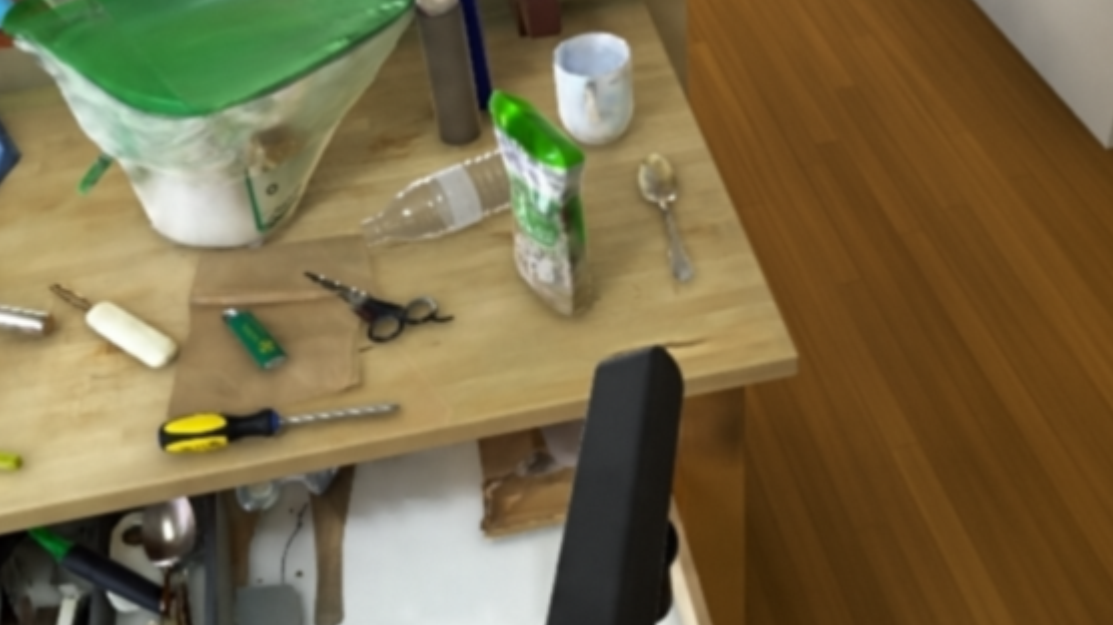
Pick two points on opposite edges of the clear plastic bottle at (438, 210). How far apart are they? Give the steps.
Actual size ≈ 5.8 cm
Edges: (424, 176), (447, 231)
Size in pixels = √((447 - 424)² + (231 - 176)²) = 60 px
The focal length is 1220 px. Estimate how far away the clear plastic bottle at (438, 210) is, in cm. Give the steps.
Depth = focal length × actual size / size in pixels = 1220 × 5.8 / 60 = 117.9 cm
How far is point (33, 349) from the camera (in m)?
1.14
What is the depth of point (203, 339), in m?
1.13
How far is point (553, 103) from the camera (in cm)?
138.1
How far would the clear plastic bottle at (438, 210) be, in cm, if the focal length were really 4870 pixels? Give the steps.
Depth = focal length × actual size / size in pixels = 4870 × 5.8 / 60 = 470.8 cm
